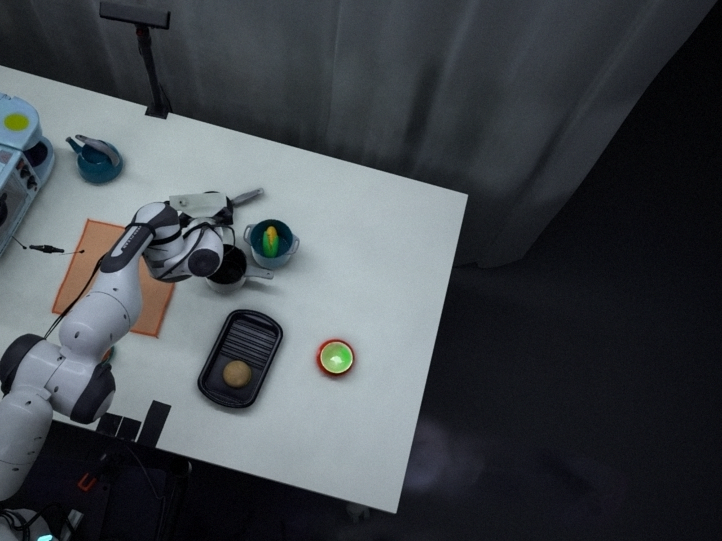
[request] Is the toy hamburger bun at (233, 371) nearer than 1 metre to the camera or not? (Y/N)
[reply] N
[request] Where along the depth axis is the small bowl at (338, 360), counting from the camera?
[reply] 1.92 metres
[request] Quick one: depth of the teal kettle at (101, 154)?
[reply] 2.07 metres
